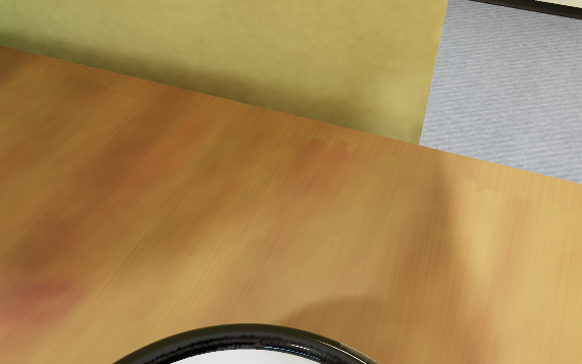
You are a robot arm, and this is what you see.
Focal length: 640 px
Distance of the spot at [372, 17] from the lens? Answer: 0.319 m.
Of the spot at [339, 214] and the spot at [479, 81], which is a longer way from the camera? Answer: The spot at [479, 81].
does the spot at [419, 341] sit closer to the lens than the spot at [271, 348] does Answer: No.
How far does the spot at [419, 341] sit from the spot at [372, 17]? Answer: 0.165 m.
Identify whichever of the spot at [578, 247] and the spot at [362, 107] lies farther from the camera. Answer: The spot at [362, 107].
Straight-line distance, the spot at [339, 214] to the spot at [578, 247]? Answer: 0.101 m.
